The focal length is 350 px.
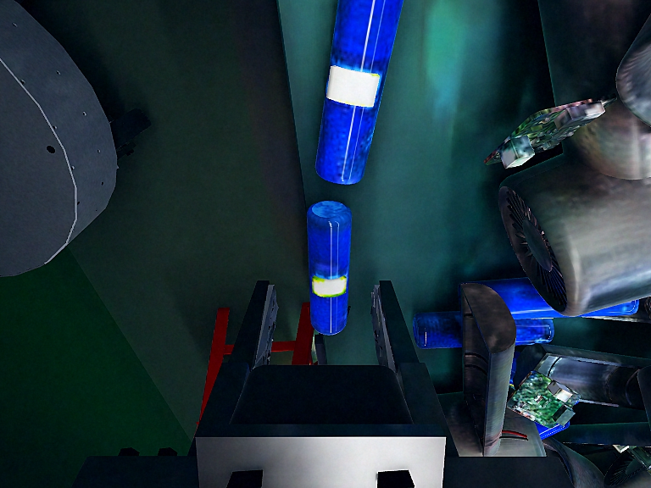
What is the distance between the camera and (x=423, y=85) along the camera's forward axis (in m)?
0.116

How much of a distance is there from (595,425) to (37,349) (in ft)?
5.756

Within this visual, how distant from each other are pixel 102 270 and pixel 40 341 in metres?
0.510

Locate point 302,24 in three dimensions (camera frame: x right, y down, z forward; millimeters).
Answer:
(-7, -67, 106)

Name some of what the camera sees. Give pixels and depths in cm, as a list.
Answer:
- blue battery cylinder [325,319]: 15.5 cm

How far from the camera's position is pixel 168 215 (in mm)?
1009

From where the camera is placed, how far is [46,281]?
115.5 cm

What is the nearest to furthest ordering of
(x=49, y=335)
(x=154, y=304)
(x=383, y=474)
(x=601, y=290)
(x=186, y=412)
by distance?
(x=383, y=474), (x=601, y=290), (x=154, y=304), (x=49, y=335), (x=186, y=412)

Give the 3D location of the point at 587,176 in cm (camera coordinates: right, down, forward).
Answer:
(7.4, -1.9, 9.8)

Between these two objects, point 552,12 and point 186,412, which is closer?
point 552,12

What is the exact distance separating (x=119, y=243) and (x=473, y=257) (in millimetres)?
1148

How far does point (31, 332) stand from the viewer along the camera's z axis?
1300mm

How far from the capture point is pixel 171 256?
3.590 ft

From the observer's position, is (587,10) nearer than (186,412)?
Yes

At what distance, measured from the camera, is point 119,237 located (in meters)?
1.054

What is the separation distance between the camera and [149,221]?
1021 mm

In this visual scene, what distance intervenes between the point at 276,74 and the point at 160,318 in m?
0.939

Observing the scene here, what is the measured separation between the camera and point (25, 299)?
3.944 feet
